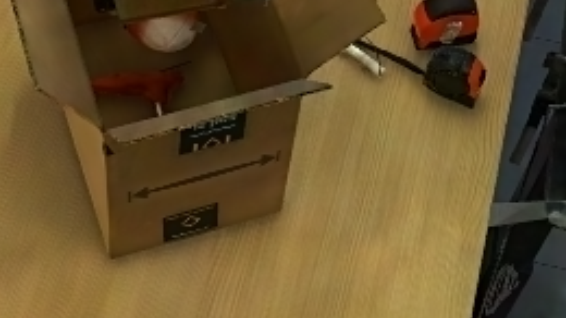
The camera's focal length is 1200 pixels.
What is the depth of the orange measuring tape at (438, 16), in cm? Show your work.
Actual size ≈ 8.1 cm
Opposite edges: (413, 22), (478, 14)
Apparent size = sqrt((478 - 413)^2 + (22 - 14)^2) = 65 px
Distance = focal length * actual size / apparent size = 1200 * 8.1 / 65 = 149.5 cm
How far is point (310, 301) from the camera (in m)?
1.353
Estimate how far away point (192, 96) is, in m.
1.473
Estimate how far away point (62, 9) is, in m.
1.182
